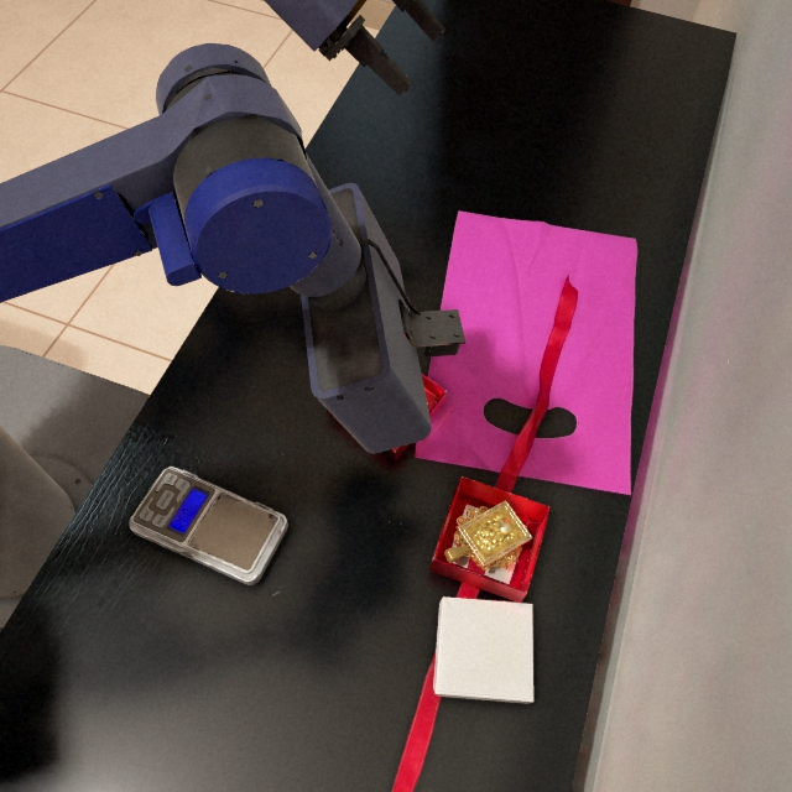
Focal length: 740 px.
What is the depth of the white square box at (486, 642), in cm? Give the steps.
Real size ≈ 7.4 cm
Opposite edges: (482, 700), (489, 600)
Size in pixels = √((489 − 482)² + (700 − 600)²) = 100 px
Distance = focal length × real size / size in pixels = 740 × 7.4 / 100 = 54.8 cm
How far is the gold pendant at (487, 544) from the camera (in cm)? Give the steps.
Real size ≈ 3.9 cm
Opposite edges: (472, 518), (496, 560)
Size in pixels = √((496 − 472)² + (560 − 518)²) = 48 px
Distance = focal length × real size / size in pixels = 740 × 3.9 / 48 = 60.1 cm
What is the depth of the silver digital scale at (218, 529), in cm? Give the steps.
Real size ≈ 11.7 cm
Opposite edges: (146, 495), (273, 553)
Size in pixels = √((273 − 146)² + (553 − 495)²) = 140 px
Distance = focal length × real size / size in pixels = 740 × 11.7 / 140 = 61.8 cm
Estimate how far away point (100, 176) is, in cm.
28.6
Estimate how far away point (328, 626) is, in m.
0.579
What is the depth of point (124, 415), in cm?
114.4
